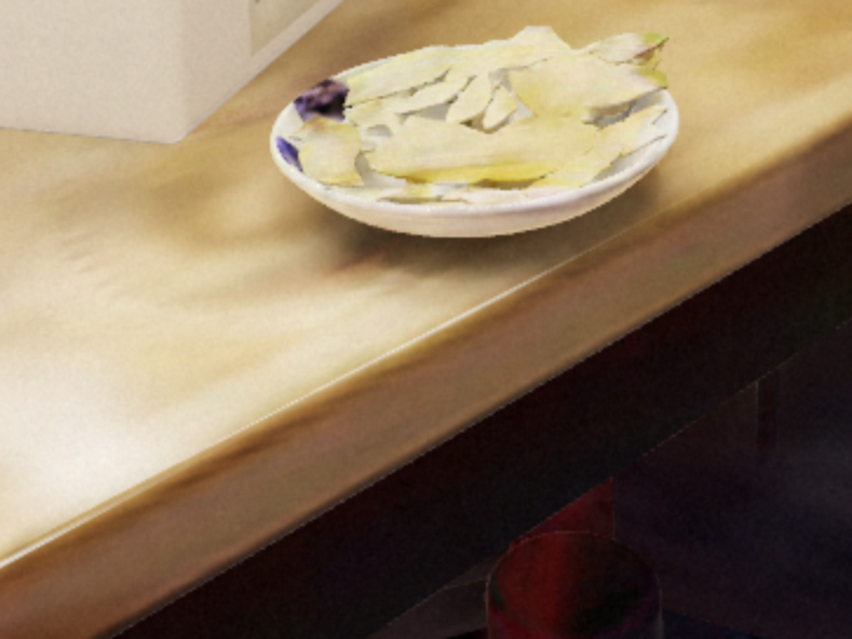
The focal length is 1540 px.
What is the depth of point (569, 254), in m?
0.488
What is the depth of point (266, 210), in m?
0.535
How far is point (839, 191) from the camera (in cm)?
57.2
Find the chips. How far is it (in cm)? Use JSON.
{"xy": [512, 156], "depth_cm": 50.1}
